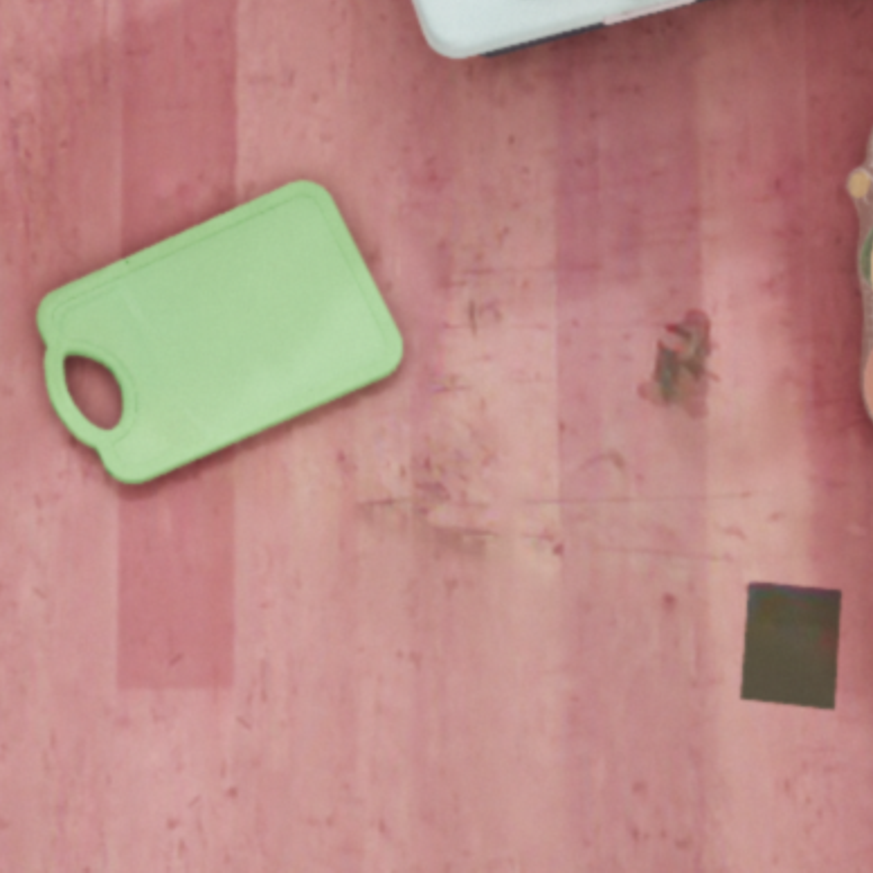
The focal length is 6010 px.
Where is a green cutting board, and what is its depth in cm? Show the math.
Location: (300, 313)
Edge pixels: (54, 408), (366, 267)
Span in pixels = √((366 - 54)² + (408 - 267)²) = 342 px
Physical span ≈ 14.0 cm
Distance from the camera = focal length · physical span / span in pixels = 6010 · 14.0 / 342 = 246.0 cm
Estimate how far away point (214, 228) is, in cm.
245.2
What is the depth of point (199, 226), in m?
2.452
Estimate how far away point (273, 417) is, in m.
2.430
